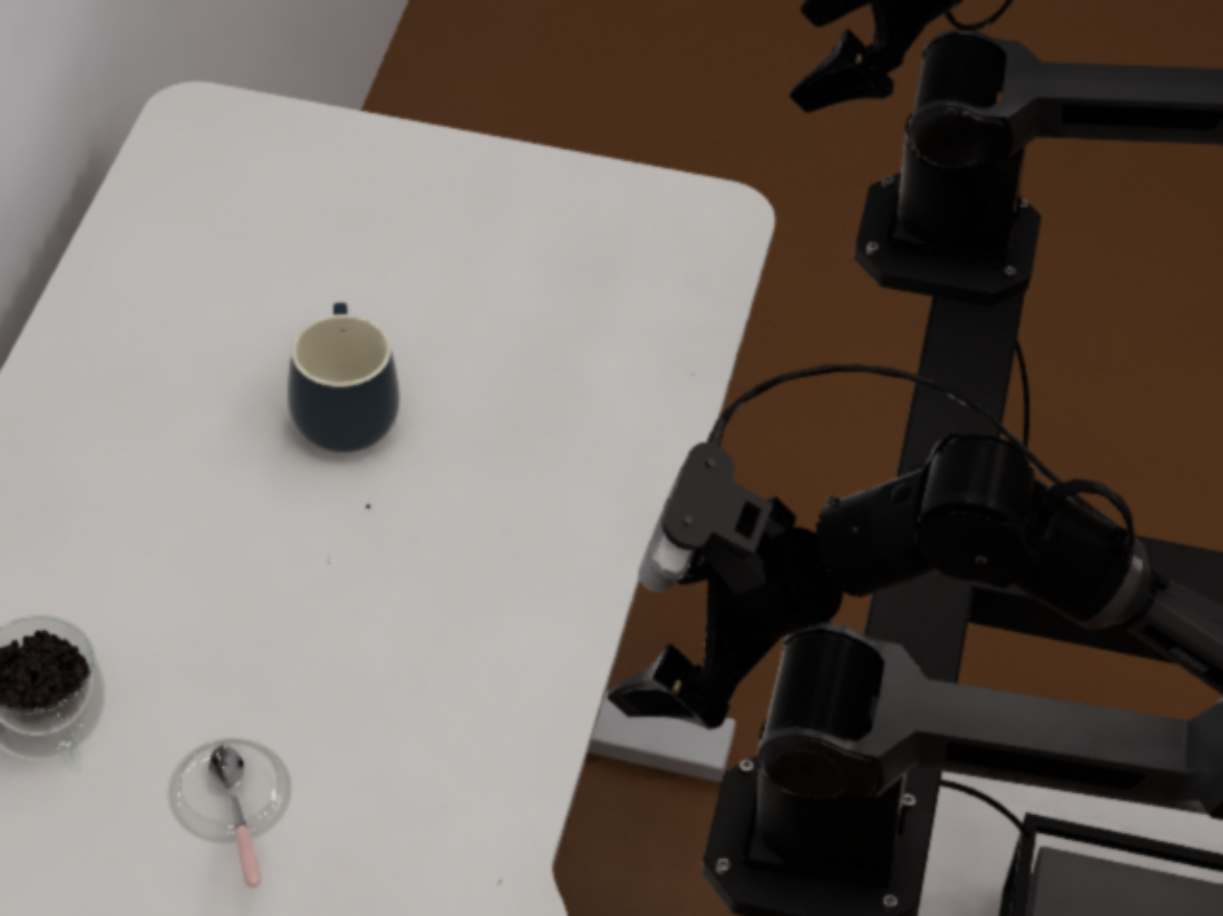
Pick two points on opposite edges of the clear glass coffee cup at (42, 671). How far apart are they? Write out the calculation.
Actual size: about 10.8 cm
Opposite edges: (15, 756), (59, 619)
Size in pixels = sqrt((59 - 15)^2 + (756 - 619)^2) = 144 px
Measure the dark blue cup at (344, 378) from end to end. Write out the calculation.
Actual size: about 12.8 cm
Opposite edges: (344, 302), (344, 451)
Size in pixels = 451 - 302 = 149 px
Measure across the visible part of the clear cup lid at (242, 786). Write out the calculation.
Actual size: about 9.0 cm
Opposite edges: (170, 806), (289, 774)
Size in pixels = sqrt((289 - 170)^2 + (806 - 774)^2) = 123 px
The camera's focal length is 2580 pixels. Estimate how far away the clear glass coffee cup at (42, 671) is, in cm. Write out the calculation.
Depth = focal length * actual size / size in pixels = 2580 * 10.8 / 144 = 193.5 cm
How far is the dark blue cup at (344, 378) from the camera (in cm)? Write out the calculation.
Depth = focal length * actual size / size in pixels = 2580 * 12.8 / 149 = 221.6 cm
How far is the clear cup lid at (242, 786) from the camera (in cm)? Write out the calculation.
Depth = focal length * actual size / size in pixels = 2580 * 9.0 / 123 = 188.8 cm
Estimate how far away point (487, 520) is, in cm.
209.1
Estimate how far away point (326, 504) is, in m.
2.100
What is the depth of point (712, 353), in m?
2.213
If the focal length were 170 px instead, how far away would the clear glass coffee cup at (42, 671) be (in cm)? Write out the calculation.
Depth = focal length * actual size / size in pixels = 170 * 10.8 / 144 = 12.8 cm
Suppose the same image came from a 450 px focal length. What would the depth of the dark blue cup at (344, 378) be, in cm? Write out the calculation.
Depth = focal length * actual size / size in pixels = 450 * 12.8 / 149 = 38.7 cm
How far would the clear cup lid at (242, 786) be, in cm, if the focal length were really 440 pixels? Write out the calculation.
Depth = focal length * actual size / size in pixels = 440 * 9.0 / 123 = 32.2 cm
